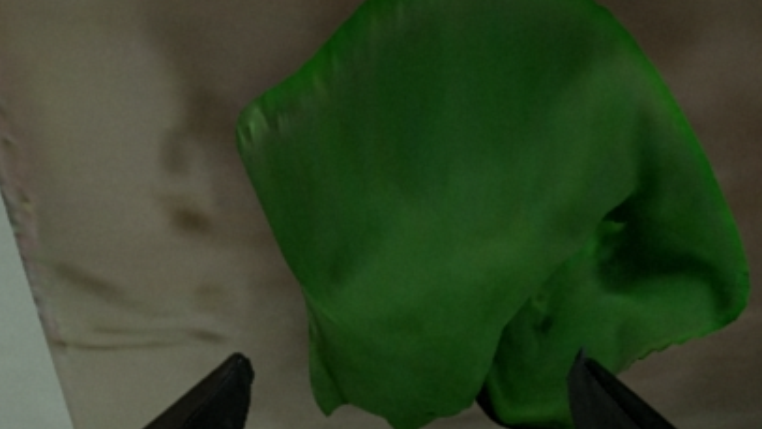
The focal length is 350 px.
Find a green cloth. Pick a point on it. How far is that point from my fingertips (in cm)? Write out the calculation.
Where the fingertips would meet: at (407, 370), depth ~ 10.3 cm
Green cloth: at (530, 188), depth ~ 8.5 cm
Forward = object depth - fingertip depth = 8.5 - 10.3 = -1.8 cm
Right of the fingertips ~ 2.9 cm
Down from the fingertips ~ -4.9 cm
Distance = sqrt(forward**2 + right**2 + down**2) = sqrt((-1.8)**2 + 2.9**2 + (-4.9)**2) = 6.0 cm
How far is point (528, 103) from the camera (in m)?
0.080
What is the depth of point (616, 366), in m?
0.120
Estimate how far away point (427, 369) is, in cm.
12.0
